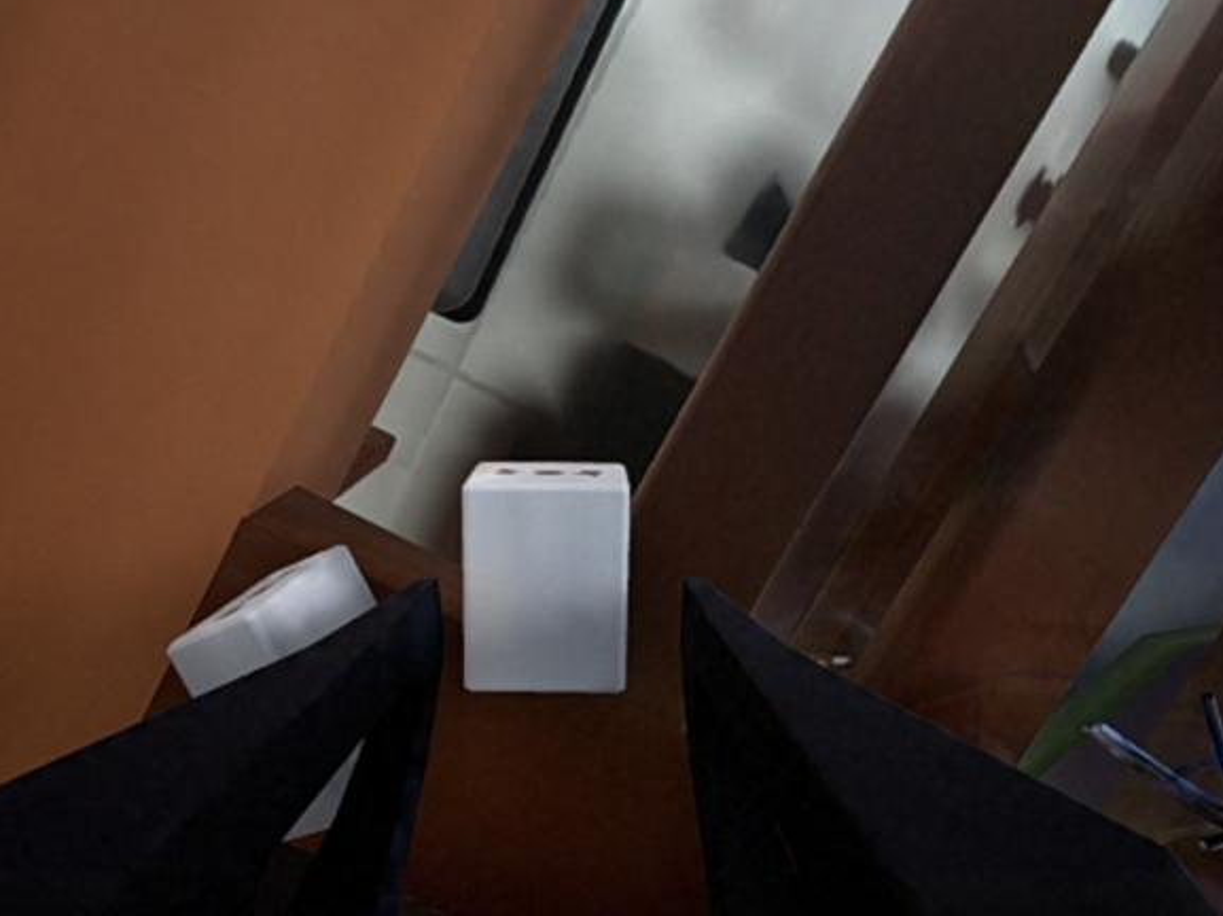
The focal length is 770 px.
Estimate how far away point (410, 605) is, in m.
0.102
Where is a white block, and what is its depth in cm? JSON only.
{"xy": [528, 567], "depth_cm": 11.5}
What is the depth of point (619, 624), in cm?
11.6
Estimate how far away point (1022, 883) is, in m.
0.044
